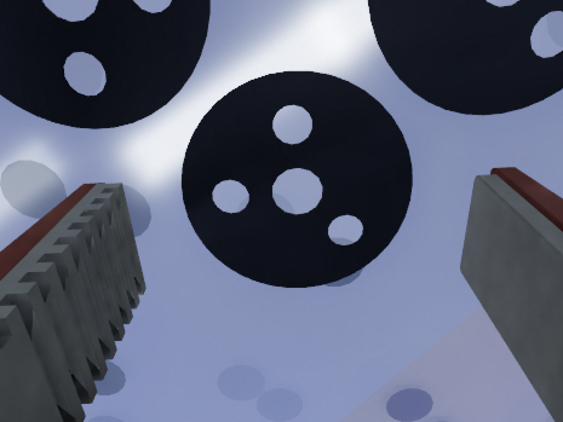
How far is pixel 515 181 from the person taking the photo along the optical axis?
0.07 m

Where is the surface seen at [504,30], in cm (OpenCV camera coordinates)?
(3.9, -3.1, 8.0)

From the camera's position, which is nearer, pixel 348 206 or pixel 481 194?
pixel 481 194

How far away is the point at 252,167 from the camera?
0.298 feet

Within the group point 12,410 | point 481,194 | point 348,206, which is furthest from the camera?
point 348,206

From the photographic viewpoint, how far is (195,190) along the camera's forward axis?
93 mm

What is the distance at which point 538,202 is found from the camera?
0.06 meters

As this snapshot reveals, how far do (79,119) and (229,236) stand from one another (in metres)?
0.04

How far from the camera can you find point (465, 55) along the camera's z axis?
0.269 feet

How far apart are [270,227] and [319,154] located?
1.9 centimetres

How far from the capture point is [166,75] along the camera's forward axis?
0.08m

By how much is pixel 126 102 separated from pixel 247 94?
22 millimetres

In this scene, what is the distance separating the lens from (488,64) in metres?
0.08

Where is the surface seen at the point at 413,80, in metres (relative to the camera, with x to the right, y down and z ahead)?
(0.024, -0.023, 0.084)

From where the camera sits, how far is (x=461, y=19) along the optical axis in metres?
0.08

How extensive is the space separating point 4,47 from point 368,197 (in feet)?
0.23

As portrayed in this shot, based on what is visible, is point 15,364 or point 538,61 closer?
point 15,364
